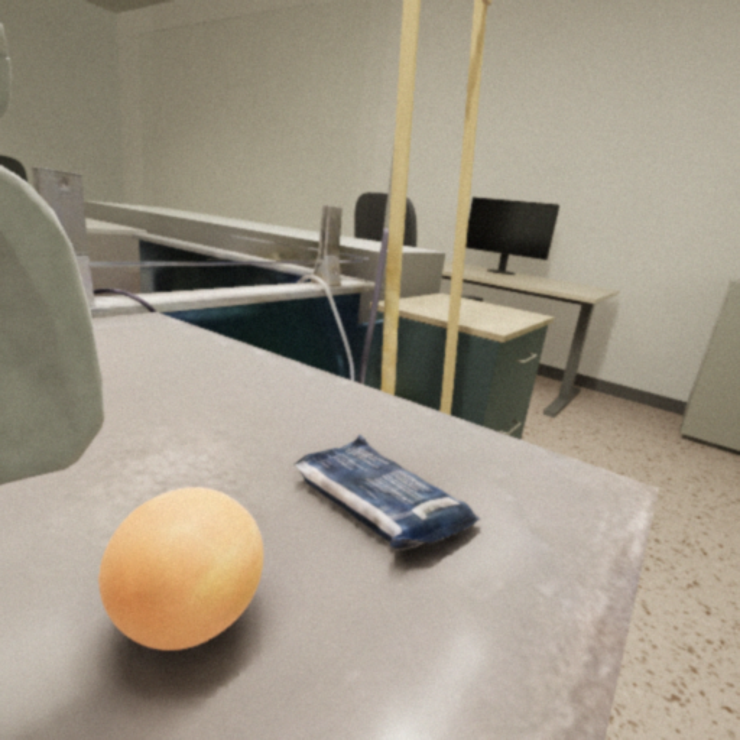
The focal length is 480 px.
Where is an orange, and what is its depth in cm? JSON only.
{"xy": [164, 568], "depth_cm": 15.8}
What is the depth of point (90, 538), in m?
0.232
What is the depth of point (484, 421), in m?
1.309
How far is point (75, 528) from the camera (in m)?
0.237
